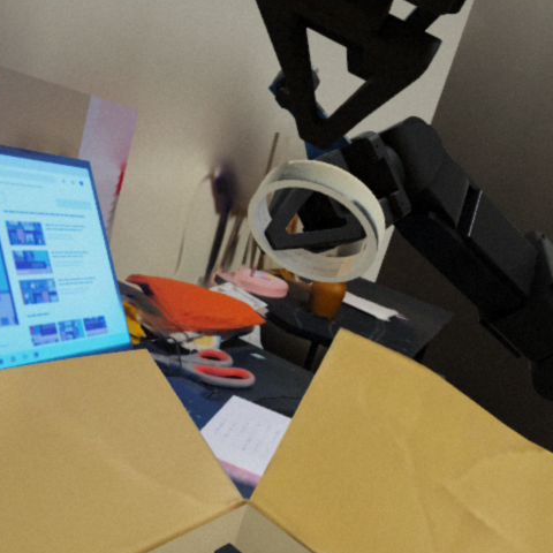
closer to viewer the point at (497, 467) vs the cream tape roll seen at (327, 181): the point at (497, 467)
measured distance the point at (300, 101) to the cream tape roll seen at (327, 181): 8.8 centimetres
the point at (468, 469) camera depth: 22.5 centimetres
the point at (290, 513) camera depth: 25.5 centimetres
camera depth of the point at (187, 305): 80.1 centimetres
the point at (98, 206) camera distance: 64.5 centimetres
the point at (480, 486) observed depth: 22.0 centimetres
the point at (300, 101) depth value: 24.9 centimetres
